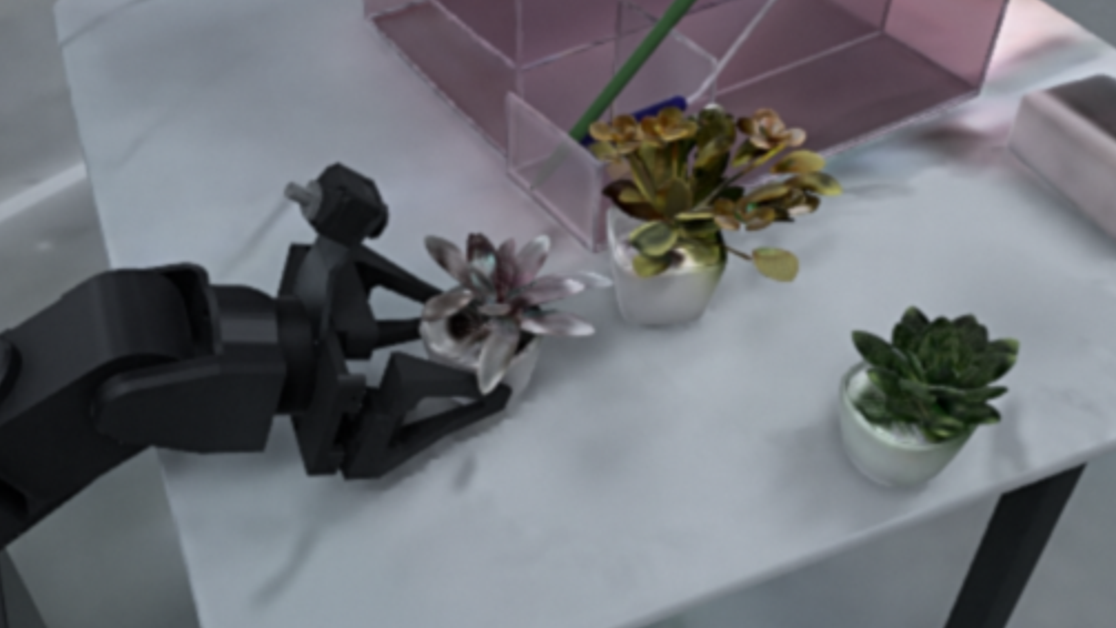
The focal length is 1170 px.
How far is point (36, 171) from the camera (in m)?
2.062
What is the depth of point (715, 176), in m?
0.607
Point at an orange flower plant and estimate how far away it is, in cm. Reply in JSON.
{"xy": [666, 245], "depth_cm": 55.7}
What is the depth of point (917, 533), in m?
1.399
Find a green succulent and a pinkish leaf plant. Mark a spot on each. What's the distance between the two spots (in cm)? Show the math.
Green succulent: pixel (910, 387), depth ~ 51.9 cm
Pinkish leaf plant: pixel (500, 329), depth ~ 55.7 cm
Gap in the image plane ~ 18.2 cm
Depth gap = 55.7 - 51.9 = 3.8 cm
Total distance = sqrt(gap in the image plane**2 + depth gap**2) = sqrt(18.2**2 + 3.8**2) = 18.6 cm
